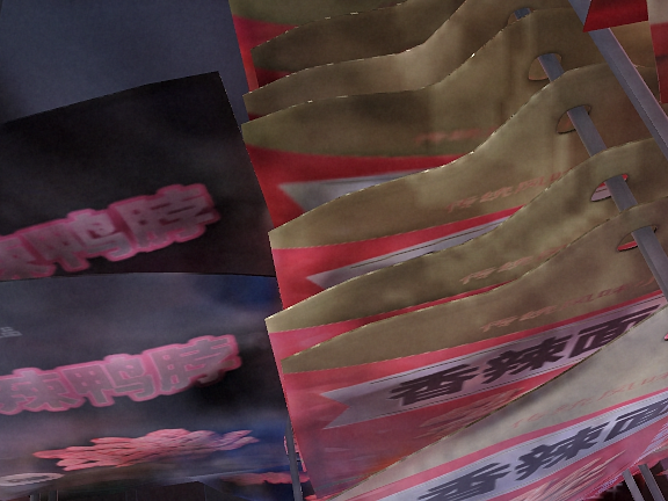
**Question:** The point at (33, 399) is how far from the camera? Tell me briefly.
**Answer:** Close to 27.1 centimeters.

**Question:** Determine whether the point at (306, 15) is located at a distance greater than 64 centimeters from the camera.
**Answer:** nope

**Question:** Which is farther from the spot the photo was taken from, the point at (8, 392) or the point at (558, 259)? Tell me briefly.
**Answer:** The point at (8, 392), by depth.

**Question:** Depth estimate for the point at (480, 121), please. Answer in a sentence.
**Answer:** I'd say 27.5 centimeters.

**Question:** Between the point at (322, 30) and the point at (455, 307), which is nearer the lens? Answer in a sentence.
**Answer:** The point at (455, 307) is nearer.

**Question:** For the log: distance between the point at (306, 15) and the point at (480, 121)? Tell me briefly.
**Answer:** Estimated: 10.9 centimeters.

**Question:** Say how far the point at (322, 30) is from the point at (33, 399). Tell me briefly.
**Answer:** roughly 19.0 centimeters

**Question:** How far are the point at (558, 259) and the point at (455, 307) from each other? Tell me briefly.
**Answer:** Roughly 3.5 centimeters.

